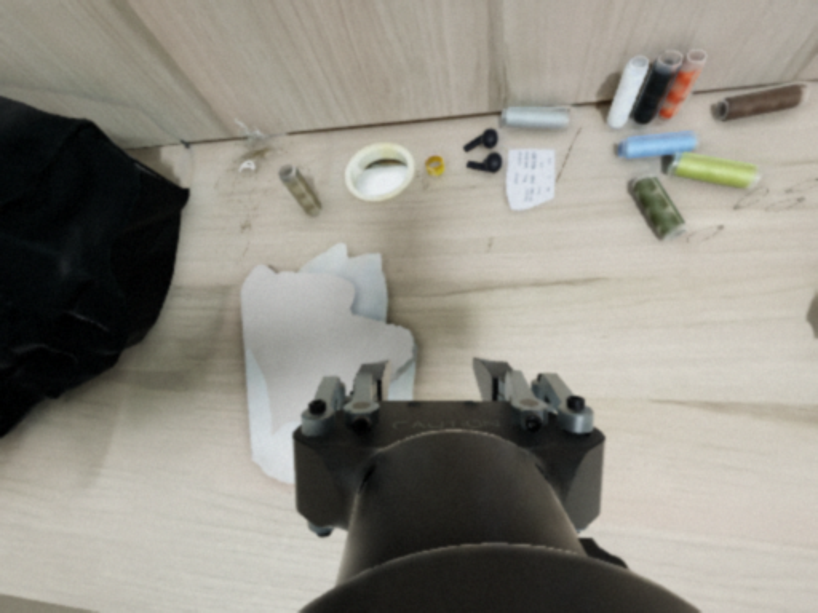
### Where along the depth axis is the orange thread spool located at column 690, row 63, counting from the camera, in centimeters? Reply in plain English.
Approximately 30.5 cm.

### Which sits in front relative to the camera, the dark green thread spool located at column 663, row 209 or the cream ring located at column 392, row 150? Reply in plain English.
The dark green thread spool is closer to the camera.

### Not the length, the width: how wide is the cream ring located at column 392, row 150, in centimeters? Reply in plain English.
7.2 cm, roughly.

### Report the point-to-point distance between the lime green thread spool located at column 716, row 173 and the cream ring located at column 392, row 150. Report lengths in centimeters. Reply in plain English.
Looks like 28.6 cm.

